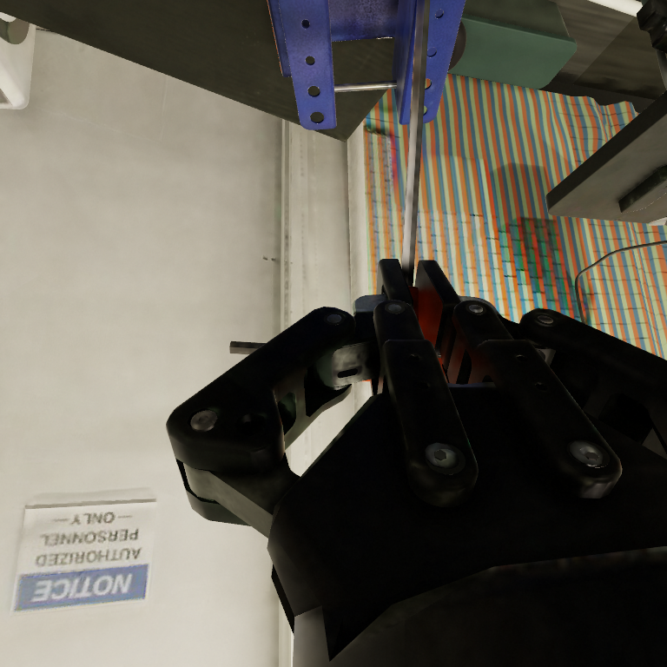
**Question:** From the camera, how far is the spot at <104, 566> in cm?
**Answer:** about 92.6 cm

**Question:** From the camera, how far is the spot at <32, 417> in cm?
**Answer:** about 97.4 cm

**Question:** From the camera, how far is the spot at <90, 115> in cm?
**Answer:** about 120.4 cm

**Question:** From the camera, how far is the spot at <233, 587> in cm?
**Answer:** about 97.3 cm

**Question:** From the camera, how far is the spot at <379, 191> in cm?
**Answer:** about 109.5 cm

